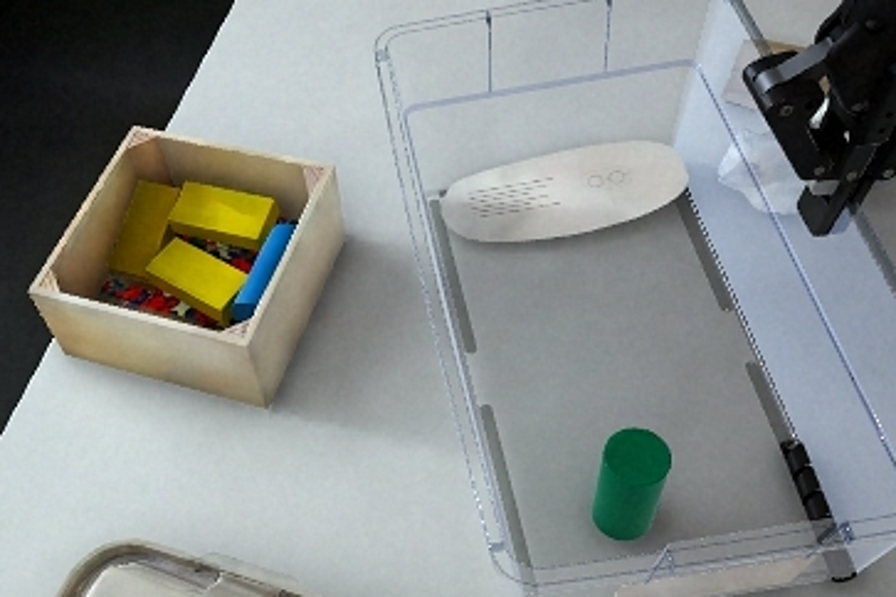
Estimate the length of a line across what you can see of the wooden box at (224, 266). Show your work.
Actual size: about 14.8 cm
Edges: (69, 225), (320, 292)
Size in the image = sqrt((320 - 69)^2 + (292 - 225)^2) = 260 px
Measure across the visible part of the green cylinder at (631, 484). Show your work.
Actual size: about 2.8 cm
Edges: (599, 473), (661, 494)
Size in the image = sqrt((661 - 599)^2 + (494 - 473)^2) = 65 px
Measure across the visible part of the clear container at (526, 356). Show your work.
Actual size: about 20.1 cm
Edges: (435, 342), (880, 244)
Size in the image = sqrt((880 - 435)^2 + (342 - 244)^2) = 456 px
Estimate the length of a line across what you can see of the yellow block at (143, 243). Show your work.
Actual size: about 6.2 cm
Edges: (130, 278), (166, 185)
Size in the image = sqrt((166 - 130)^2 + (278 - 185)^2) = 100 px
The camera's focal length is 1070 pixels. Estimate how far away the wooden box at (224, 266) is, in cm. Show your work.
Distance = focal length * actual size / size in the image = 1070 * 14.8 / 260 = 60.9 cm
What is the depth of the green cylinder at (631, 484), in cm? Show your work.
Distance = focal length * actual size / size in the image = 1070 * 2.8 / 65 = 46.1 cm
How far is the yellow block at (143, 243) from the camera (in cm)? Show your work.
Distance = focal length * actual size / size in the image = 1070 * 6.2 / 100 = 66.3 cm
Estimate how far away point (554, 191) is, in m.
0.648
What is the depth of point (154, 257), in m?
0.643
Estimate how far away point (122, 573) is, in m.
0.468
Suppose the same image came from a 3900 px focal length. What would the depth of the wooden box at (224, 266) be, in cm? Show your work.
Distance = focal length * actual size / size in the image = 3900 * 14.8 / 260 = 222.0 cm
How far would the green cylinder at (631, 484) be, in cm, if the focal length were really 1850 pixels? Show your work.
Distance = focal length * actual size / size in the image = 1850 * 2.8 / 65 = 79.7 cm
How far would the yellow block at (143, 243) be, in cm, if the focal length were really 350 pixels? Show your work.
Distance = focal length * actual size / size in the image = 350 * 6.2 / 100 = 21.7 cm
